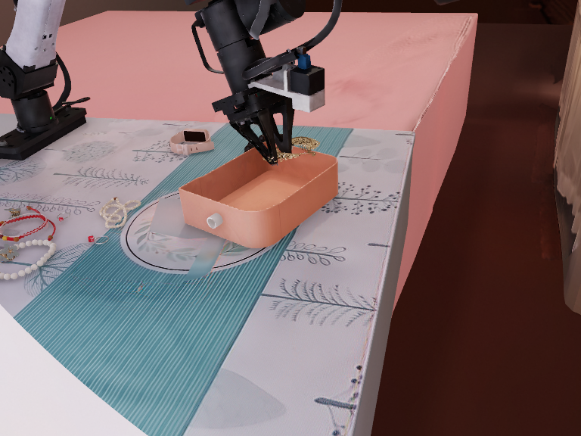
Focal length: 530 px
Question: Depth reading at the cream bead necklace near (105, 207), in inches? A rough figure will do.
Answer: The camera is separated from the cream bead necklace near (105, 207) by 29 inches.

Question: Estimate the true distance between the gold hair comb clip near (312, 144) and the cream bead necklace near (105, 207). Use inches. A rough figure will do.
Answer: The straight-line distance between the gold hair comb clip near (312, 144) and the cream bead necklace near (105, 207) is 12 inches.

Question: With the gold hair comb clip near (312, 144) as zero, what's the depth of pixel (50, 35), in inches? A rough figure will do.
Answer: The distance from the camera to pixel (50, 35) exceeds that to the gold hair comb clip near (312, 144) by 5 inches.

